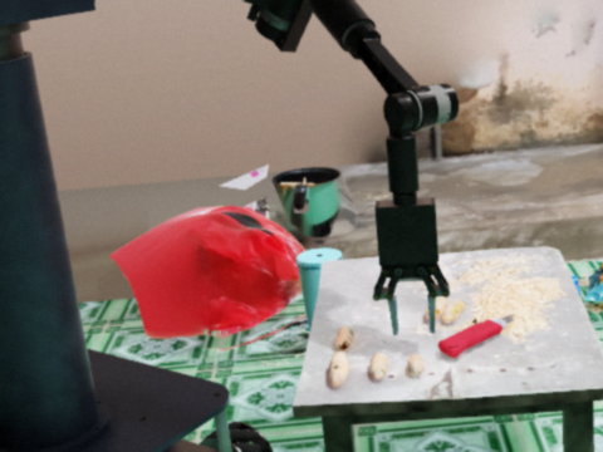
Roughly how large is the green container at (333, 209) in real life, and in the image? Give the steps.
True span ≈ 19.2 cm
Edge pixels: (286, 213), (348, 189)
Span in pixels = √((348 − 286)² + (213 − 189)²) = 66 px
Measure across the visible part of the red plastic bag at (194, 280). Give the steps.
True span ≈ 43.8 cm
Edge pixels: (138, 306), (292, 236)
Span in pixels = √((292 − 138)² + (306 − 236)²) = 169 px
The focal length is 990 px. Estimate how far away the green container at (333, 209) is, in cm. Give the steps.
Distance = focal length × true span ÷ span in pixels = 990 × 19.2 ÷ 66 = 288.0 cm
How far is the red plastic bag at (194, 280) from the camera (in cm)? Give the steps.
Distance = focal length × true span ÷ span in pixels = 990 × 43.8 ÷ 169 = 256.6 cm
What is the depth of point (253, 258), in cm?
240.3
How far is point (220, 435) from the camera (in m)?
1.61
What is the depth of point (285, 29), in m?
1.72
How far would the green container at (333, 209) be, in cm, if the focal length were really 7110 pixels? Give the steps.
Distance = focal length × true span ÷ span in pixels = 7110 × 19.2 ÷ 66 = 2068.4 cm
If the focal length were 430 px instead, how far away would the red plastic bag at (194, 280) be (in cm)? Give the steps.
Distance = focal length × true span ÷ span in pixels = 430 × 43.8 ÷ 169 = 111.4 cm
